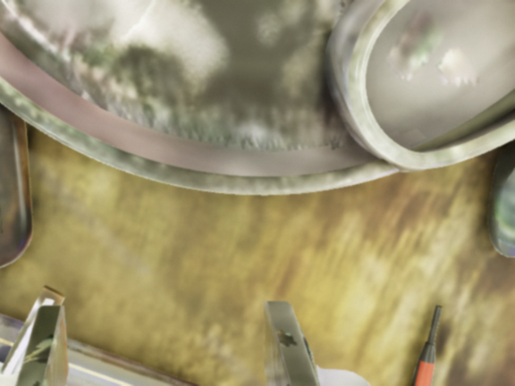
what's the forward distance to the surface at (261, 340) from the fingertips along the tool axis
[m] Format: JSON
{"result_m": 0.085}
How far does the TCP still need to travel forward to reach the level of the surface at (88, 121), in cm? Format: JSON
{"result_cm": 6.8}
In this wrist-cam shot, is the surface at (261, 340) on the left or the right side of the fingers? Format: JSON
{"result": "right"}
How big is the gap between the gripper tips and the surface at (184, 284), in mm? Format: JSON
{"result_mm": 99}
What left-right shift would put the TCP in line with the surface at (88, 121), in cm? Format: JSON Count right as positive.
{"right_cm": -2.7}
